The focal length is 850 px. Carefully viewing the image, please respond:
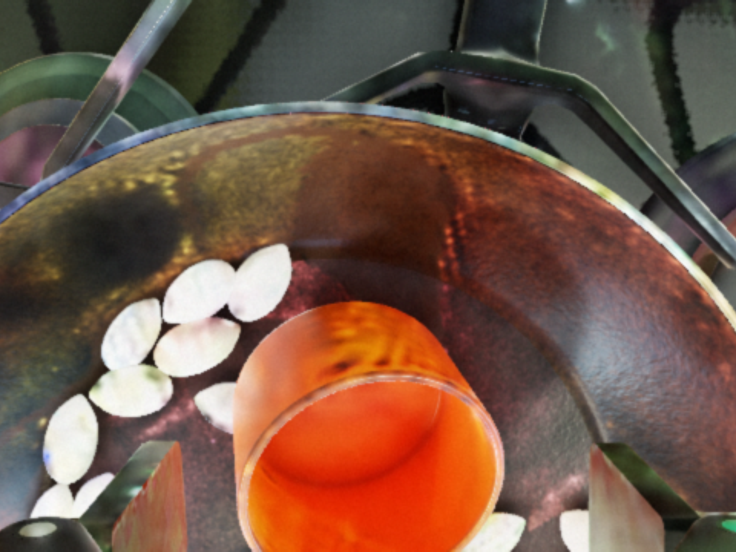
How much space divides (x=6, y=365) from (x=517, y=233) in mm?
117

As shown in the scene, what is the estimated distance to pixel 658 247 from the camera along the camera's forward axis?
16.3cm

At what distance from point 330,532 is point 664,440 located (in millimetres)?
79

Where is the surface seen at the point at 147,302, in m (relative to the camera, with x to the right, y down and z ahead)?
(-0.051, 0.006, 0.198)

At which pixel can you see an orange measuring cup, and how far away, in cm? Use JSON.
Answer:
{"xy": [347, 374], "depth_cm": 15.3}

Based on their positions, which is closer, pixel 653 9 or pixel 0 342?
pixel 0 342

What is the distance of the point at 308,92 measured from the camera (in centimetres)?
25.4

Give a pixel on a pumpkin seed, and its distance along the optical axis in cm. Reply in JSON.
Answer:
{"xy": [80, 427], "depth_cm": 20.1}

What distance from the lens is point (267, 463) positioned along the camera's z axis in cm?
19.3

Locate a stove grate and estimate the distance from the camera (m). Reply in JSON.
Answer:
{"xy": [477, 92], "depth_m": 0.212}

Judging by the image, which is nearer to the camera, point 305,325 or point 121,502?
point 121,502

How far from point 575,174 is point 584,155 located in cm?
10.1

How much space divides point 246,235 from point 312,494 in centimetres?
6.2

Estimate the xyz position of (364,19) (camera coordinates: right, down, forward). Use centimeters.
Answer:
(-0.1, -7.6, 25.2)

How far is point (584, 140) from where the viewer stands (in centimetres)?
25.5

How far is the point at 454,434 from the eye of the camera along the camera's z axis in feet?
0.62

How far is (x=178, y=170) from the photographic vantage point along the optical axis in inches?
6.82

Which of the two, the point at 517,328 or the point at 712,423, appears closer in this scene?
the point at 712,423

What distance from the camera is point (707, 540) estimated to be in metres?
0.10

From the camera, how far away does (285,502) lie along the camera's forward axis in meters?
0.19
